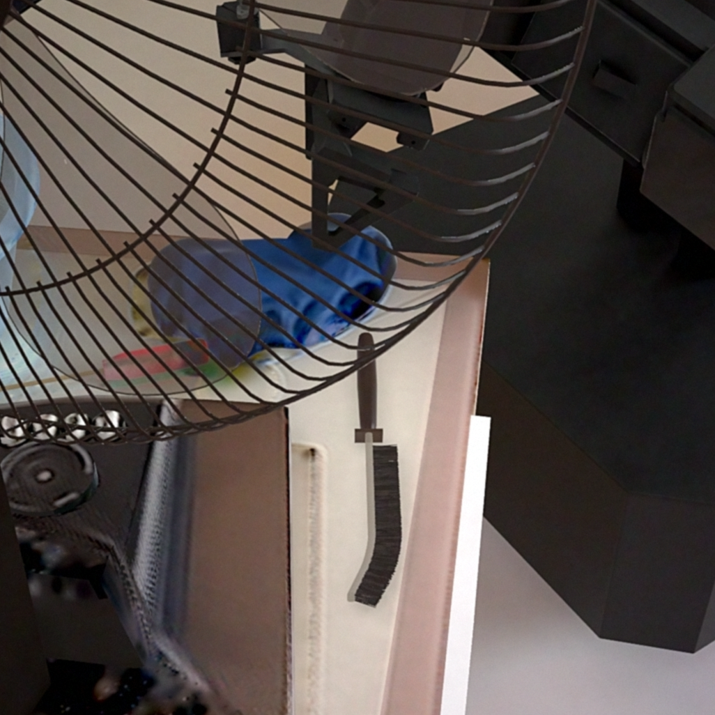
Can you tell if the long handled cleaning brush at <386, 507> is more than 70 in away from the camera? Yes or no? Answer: no
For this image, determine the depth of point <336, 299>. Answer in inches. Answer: 34.4 in
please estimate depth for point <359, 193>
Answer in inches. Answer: 54.3 in
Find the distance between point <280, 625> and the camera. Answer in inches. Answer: 25.9 in
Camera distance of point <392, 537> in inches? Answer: 28.7 in
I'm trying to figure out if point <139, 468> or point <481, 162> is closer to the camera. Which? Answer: point <139, 468>
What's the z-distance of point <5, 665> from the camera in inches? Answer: 23.0 in
